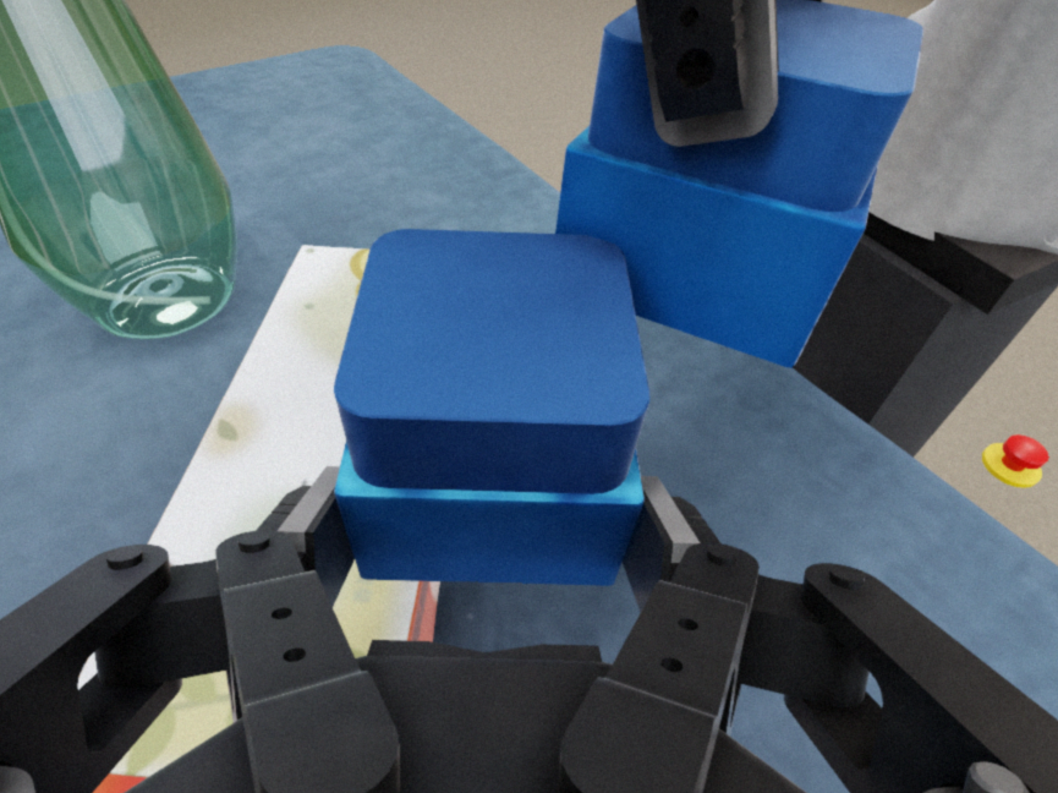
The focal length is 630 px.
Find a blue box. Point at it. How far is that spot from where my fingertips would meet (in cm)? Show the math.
Where the fingertips would meet: at (491, 510), depth: about 15.2 cm
Blue box: at (443, 342), depth: about 12.5 cm
Forward = object depth - fingertip depth = 12.5 - 15.2 = -2.7 cm
Right of the fingertips: about -0.9 cm
Down from the fingertips: about -3.8 cm
Distance = sqrt(forward^2 + right^2 + down^2) = sqrt((-2.7)^2 + (-0.9)^2 + (-3.8)^2) = 4.7 cm
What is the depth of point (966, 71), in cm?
33.4
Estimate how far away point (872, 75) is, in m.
0.116
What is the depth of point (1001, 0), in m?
0.312
